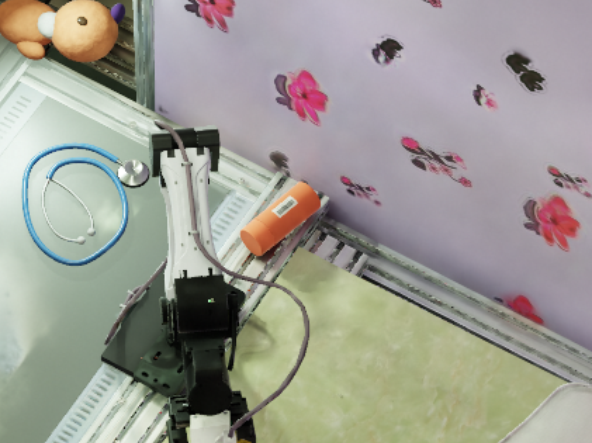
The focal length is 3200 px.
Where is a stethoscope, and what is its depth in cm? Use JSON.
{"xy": [138, 172], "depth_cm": 468.0}
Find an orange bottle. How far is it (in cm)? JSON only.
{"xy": [283, 221], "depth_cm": 461.2}
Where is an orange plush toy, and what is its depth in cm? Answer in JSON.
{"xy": [96, 35], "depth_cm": 473.1}
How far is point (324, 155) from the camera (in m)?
4.601
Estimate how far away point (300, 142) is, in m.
4.611
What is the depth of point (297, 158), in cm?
464.8
